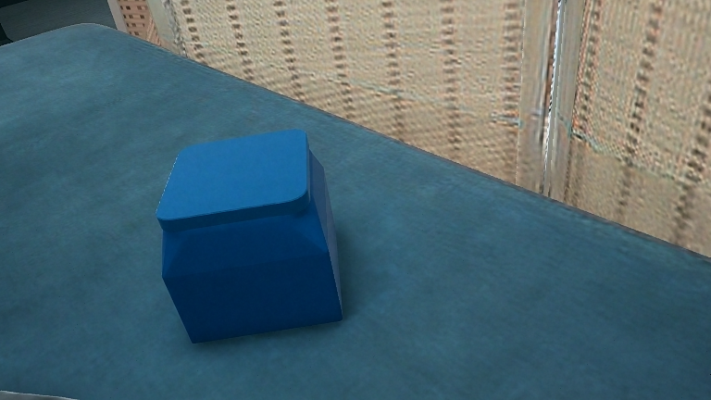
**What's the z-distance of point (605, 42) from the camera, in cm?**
40.3 cm

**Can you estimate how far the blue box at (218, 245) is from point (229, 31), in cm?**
46.5 cm

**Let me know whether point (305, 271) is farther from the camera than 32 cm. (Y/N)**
N

